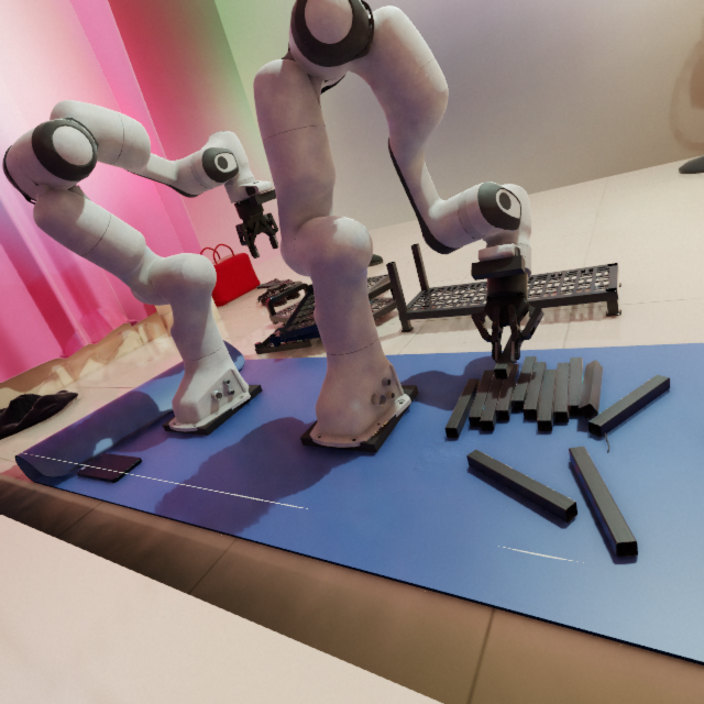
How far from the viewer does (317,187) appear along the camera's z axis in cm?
74.0

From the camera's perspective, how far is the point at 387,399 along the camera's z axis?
0.864 metres

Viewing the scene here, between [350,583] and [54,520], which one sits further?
[54,520]

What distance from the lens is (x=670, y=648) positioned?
39.0cm

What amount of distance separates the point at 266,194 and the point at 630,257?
3.587ft

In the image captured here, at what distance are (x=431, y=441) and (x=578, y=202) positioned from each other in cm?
204.8

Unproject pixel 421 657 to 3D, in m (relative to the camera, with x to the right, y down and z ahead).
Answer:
(0.071, 0.312, 0.449)

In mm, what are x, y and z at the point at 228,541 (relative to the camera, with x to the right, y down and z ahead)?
(-194, 298, 691)

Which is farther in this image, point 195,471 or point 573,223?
point 573,223

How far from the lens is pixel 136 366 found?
1820 mm

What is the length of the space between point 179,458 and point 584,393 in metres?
0.822

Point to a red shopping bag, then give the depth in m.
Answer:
(227, 284), 2.478 m

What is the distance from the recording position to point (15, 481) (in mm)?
1129

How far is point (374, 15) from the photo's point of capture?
0.677 metres

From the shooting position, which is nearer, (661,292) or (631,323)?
(631,323)

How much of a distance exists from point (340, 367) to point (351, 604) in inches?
16.44

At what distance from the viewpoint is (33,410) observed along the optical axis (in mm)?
1518

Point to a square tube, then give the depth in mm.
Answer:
(534, 391), 779 mm

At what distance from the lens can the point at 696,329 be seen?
0.860 m
